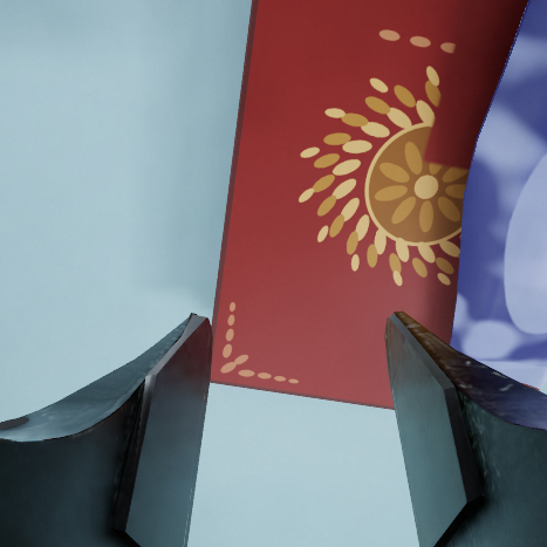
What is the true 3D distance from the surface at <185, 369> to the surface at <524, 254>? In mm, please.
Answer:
Approximately 132 millimetres.
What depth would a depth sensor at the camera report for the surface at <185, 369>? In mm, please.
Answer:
The surface at <185, 369> sits about 121 millimetres away.
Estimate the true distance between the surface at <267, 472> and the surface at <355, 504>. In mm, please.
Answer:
Somewhere around 68 millimetres.
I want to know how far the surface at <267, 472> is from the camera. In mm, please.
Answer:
Roughly 344 millimetres.
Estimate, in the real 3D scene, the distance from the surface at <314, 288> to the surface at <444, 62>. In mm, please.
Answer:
Roughly 105 millimetres in a straight line.
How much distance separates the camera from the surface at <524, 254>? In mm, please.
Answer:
Maybe 183 millimetres.
